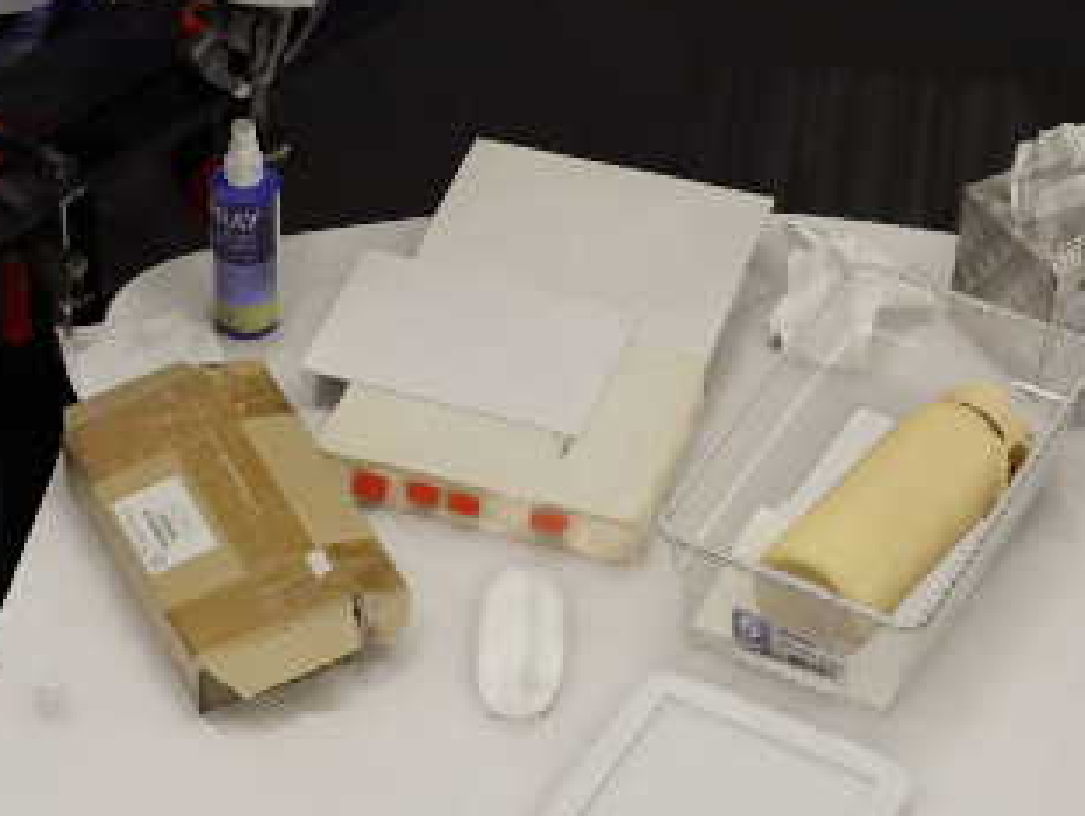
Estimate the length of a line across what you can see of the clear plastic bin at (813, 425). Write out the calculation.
Physical size ≈ 20.4 cm
Edge pixels: (748, 396), (993, 557)
Apparent size = √((993 − 748)² + (557 − 396)²) = 293 px
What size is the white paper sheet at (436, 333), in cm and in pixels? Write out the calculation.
Physical size ≈ 21.5 cm
Edge pixels: (332, 307), (608, 376)
Apparent size = √((608 − 332)² + (376 − 307)²) = 284 px
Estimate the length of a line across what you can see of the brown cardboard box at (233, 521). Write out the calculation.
Physical size ≈ 16.7 cm
Edge pixels: (126, 585), (330, 465)
Apparent size = √((330 − 126)² + (585 − 465)²) = 237 px
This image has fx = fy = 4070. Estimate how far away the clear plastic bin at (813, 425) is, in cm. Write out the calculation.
Depth = focal length × physical size ÷ apparent size = 4070 × 20.4 ÷ 293 = 283.4 cm
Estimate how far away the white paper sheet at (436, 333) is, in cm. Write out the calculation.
Depth = focal length × physical size ÷ apparent size = 4070 × 21.5 ÷ 284 = 308.1 cm
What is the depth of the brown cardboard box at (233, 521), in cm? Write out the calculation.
Depth = focal length × physical size ÷ apparent size = 4070 × 16.7 ÷ 237 = 286.8 cm
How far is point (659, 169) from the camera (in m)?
4.342
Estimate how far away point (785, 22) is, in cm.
453.4
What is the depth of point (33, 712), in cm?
276.9
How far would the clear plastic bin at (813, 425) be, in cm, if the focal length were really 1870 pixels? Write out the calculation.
Depth = focal length × physical size ÷ apparent size = 1870 × 20.4 ÷ 293 = 130.2 cm
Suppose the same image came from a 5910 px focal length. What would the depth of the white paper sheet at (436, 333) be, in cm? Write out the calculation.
Depth = focal length × physical size ÷ apparent size = 5910 × 21.5 ÷ 284 = 447.4 cm
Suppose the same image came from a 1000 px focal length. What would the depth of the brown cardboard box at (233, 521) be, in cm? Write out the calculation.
Depth = focal length × physical size ÷ apparent size = 1000 × 16.7 ÷ 237 = 70.5 cm
